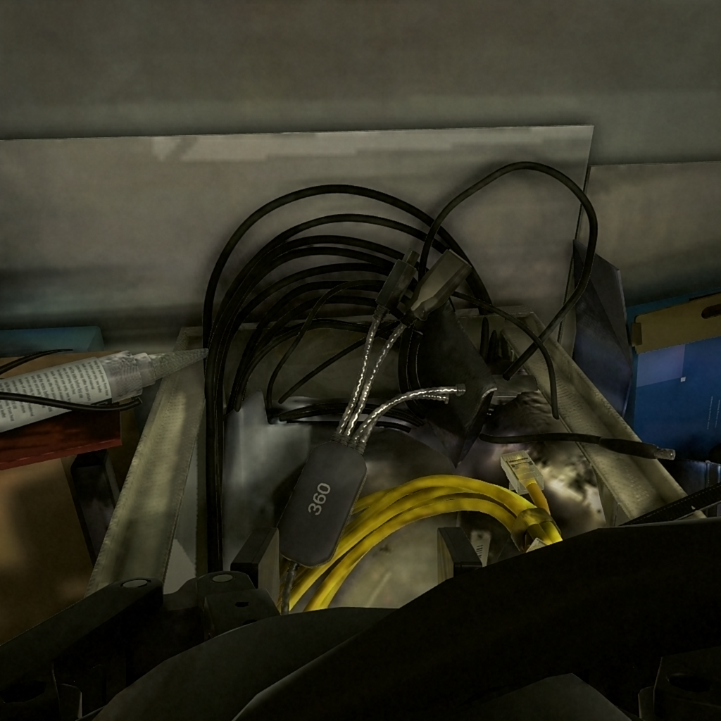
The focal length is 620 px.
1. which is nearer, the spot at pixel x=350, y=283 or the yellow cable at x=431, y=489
yellow cable at x=431, y=489
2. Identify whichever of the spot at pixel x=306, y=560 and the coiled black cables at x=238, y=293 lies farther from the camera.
coiled black cables at x=238, y=293
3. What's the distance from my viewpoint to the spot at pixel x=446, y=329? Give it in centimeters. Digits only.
34.1
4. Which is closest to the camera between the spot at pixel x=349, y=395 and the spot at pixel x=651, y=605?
spot at pixel x=651, y=605
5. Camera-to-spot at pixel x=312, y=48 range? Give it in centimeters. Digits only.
30.7
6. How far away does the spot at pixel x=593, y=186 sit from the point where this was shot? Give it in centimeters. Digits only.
35.4
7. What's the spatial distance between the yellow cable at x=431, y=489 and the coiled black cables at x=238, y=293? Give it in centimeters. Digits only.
14.1
